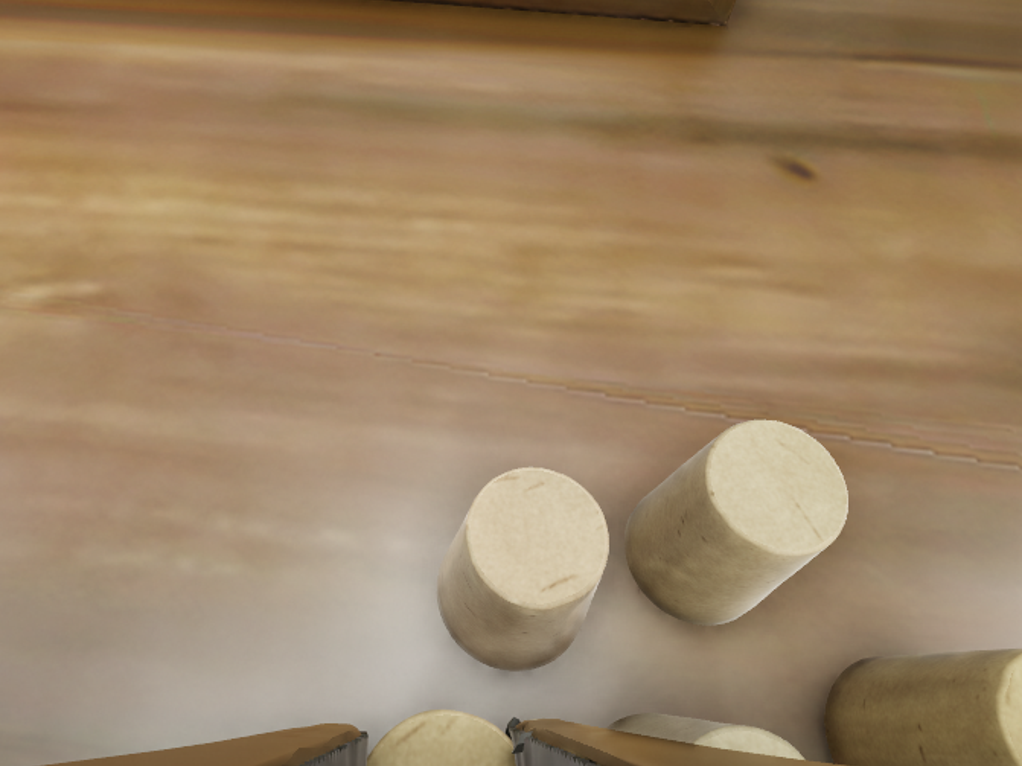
The image puts the tan cork at pixel (x=550, y=577) at a depth of 3.1 inches.
To fit around the tan cork at pixel (x=550, y=577), the fingers should spread 0.7 inches.
